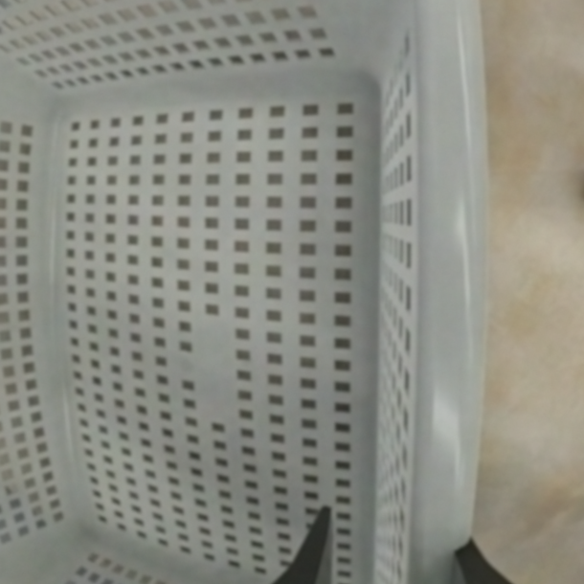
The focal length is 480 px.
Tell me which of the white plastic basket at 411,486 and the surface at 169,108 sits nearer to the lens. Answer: the white plastic basket at 411,486
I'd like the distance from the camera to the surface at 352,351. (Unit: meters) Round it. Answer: 0.21 meters
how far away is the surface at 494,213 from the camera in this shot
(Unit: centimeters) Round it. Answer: 19 centimeters
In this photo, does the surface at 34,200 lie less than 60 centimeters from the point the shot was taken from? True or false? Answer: true
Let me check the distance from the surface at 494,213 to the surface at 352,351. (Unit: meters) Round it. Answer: 0.09 meters
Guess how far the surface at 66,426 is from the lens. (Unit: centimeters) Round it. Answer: 28 centimeters
